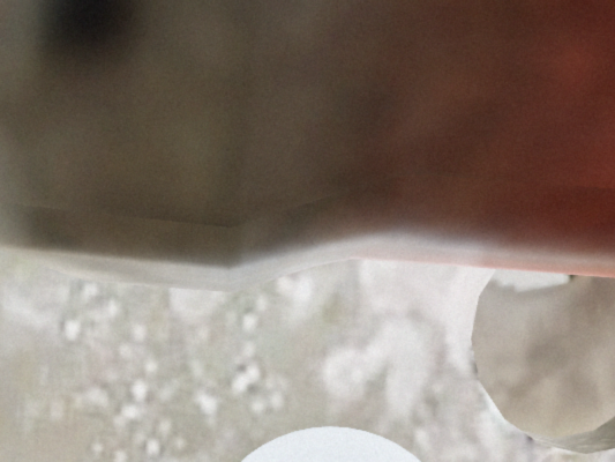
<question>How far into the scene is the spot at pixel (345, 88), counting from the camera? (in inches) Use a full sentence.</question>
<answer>In camera coordinates, the spot at pixel (345, 88) has a depth of 2.4 in.</answer>
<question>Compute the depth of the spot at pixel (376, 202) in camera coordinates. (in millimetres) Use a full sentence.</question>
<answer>The distance from the camera to the spot at pixel (376, 202) is 67 mm.</answer>
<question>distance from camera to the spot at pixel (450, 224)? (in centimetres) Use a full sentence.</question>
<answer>The spot at pixel (450, 224) lies at roughly 7.1 cm from the camera.</answer>
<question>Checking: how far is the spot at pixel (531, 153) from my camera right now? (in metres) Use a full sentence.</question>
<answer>The distance between the lens and the spot at pixel (531, 153) is 0.065 m.</answer>
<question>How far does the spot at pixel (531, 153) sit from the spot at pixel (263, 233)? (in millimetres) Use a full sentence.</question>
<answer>The real-world distance between the spot at pixel (263, 233) and the spot at pixel (531, 153) is approximately 21 mm.</answer>
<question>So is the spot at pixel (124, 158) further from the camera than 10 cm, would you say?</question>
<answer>no</answer>
